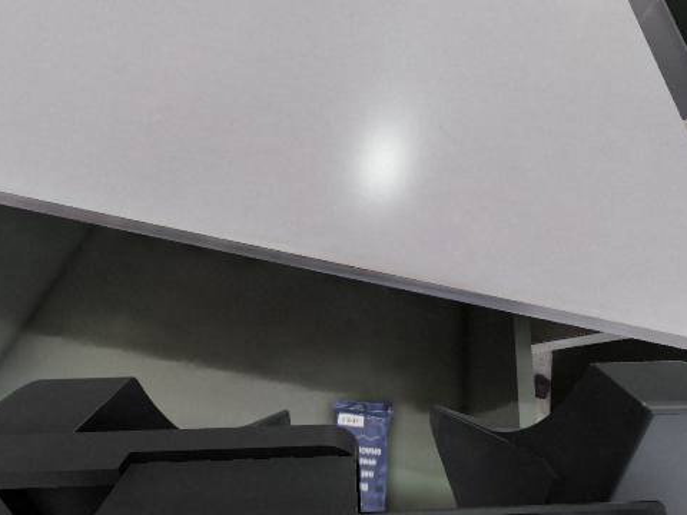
pixel (119, 55) camera range = 175 millimetres
depth to pixel (46, 449) = 38 millimetres
pixel (126, 159) depth estimate = 144 millimetres
pixel (120, 63) camera depth = 172 millimetres
far object pixel (17, 391) vs pixel (518, 391) = pixel (518, 391)
pixel (289, 149) depth estimate = 153 millimetres
